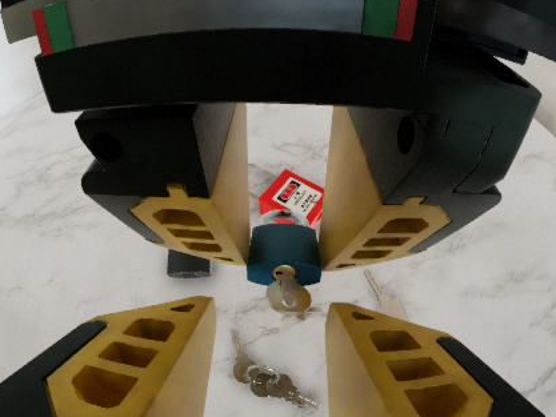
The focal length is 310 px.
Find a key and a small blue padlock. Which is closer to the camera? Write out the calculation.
Key: pixel (384, 301), depth ~ 20.1 cm
Small blue padlock: pixel (267, 241), depth ~ 10.6 cm
Comparison: 10.6 < 20.1
Closer to the camera: small blue padlock
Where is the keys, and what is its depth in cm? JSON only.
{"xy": [290, 284], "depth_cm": 9.2}
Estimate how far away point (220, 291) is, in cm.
21.0
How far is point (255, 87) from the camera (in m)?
0.032
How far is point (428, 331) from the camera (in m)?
0.063
